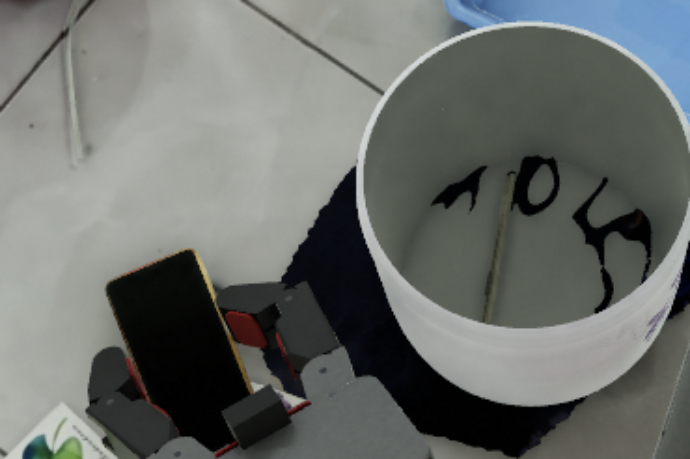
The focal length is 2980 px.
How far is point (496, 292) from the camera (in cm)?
229.7
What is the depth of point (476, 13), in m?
2.35
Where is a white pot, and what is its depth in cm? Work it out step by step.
Pixel: (590, 127)
Edges: (527, 22), (527, 406)
Apparent size = 406 - 22 = 384 px
True size ~ 28.3 cm
Depth = focal length * true size / apparent size = 2980 * 28.3 / 384 = 219.6 cm
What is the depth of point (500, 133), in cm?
230.3
